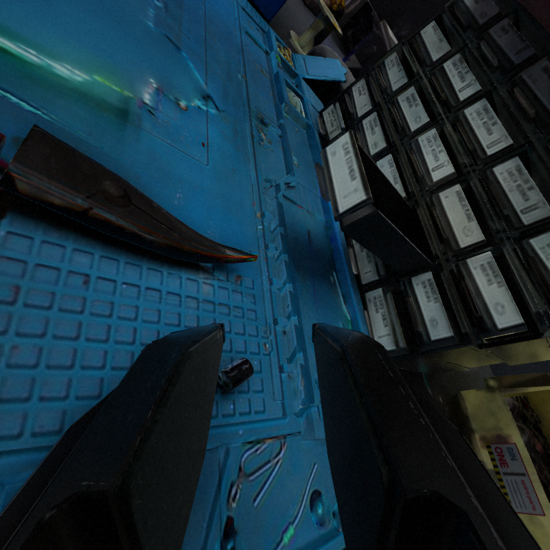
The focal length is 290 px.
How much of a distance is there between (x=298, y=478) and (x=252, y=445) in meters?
0.028

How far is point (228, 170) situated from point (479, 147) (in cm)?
16.3

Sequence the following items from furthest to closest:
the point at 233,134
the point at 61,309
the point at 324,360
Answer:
the point at 233,134 → the point at 61,309 → the point at 324,360

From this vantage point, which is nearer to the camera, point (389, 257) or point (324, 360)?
point (324, 360)

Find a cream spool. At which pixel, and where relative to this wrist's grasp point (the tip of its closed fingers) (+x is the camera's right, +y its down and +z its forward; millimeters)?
(323,21), offset (65, -348, 301)

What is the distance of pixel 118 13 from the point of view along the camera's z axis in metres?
0.156

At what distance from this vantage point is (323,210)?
0.248 metres

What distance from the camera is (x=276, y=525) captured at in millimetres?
108

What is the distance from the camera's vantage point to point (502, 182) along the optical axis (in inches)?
6.98

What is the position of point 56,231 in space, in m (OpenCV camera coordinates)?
(-0.069, -0.014, 0.093)

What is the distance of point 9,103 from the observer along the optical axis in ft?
0.321

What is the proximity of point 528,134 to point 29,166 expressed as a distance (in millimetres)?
252

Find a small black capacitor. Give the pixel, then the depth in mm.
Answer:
[243,367], 113 mm

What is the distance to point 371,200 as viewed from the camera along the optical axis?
13.0 centimetres

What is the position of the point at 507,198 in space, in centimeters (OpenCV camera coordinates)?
(13.7, -4.5, 17.3)

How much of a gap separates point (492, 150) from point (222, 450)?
225 millimetres

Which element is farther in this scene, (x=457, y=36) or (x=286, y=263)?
(x=457, y=36)

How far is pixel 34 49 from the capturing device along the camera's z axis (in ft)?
0.369

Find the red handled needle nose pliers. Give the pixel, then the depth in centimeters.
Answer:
(50, 162), 8.5 centimeters

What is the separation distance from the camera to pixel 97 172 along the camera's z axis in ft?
0.312
